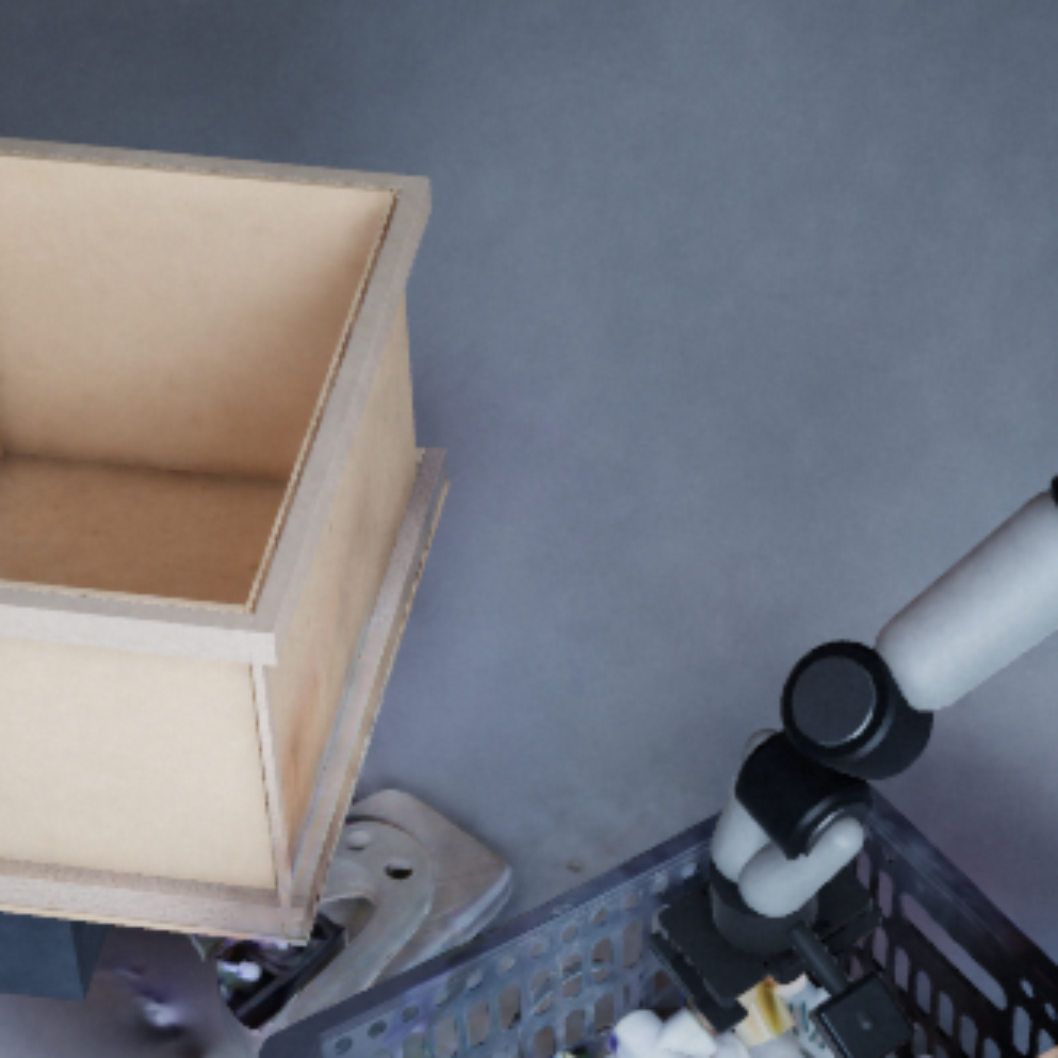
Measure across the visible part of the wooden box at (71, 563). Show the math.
Physical span ≈ 47.8 cm
Opposite edges: (31, 913), (119, 147)
Span in pixels = √((119 - 31)² + (913 - 147)²) = 771 px
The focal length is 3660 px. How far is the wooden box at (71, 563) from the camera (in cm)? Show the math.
Distance from the camera = focal length × physical span / span in pixels = 3660 × 47.8 / 771 = 226.9 cm
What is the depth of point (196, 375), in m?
2.343
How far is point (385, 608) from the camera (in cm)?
227.4
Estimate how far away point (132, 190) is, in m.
2.244
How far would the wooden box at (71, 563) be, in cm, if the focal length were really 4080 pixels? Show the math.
Distance from the camera = focal length × physical span / span in pixels = 4080 × 47.8 / 771 = 252.9 cm
